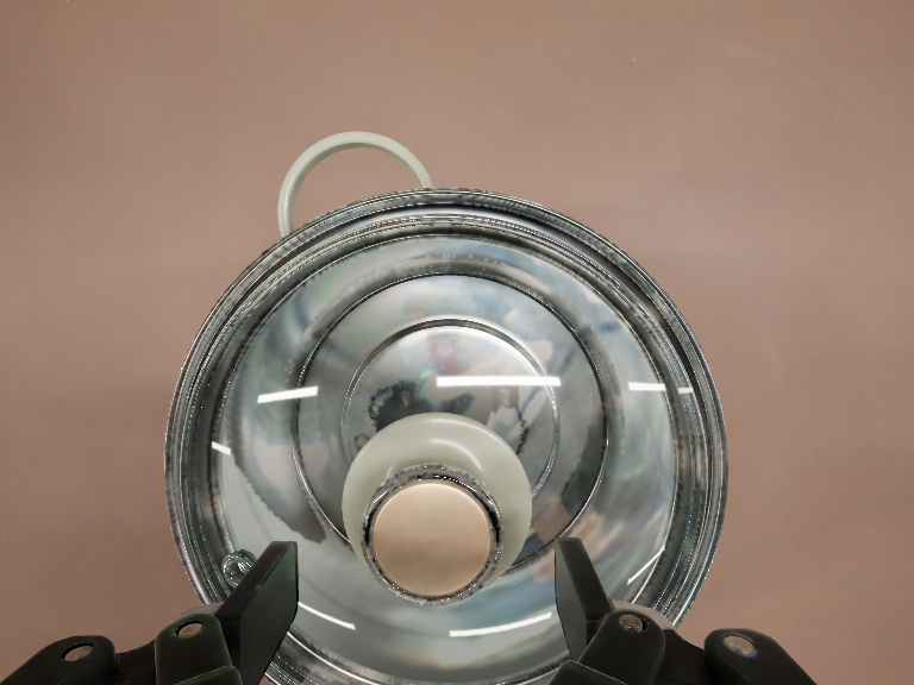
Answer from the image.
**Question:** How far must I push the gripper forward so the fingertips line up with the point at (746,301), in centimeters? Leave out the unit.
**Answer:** 19.6

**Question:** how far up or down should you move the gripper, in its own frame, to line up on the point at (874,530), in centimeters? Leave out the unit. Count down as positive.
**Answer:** 7.5

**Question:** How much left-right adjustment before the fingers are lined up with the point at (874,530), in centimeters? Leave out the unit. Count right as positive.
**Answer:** 29.6

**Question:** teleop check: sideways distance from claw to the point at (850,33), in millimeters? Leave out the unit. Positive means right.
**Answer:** 266

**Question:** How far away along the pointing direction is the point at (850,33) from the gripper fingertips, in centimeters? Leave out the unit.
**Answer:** 19.7

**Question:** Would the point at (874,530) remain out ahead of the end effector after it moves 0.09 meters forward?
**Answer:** Yes

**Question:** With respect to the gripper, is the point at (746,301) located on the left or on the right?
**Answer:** right

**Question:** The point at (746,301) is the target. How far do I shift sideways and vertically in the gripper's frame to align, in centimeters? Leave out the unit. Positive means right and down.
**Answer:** 20.3, -8.5

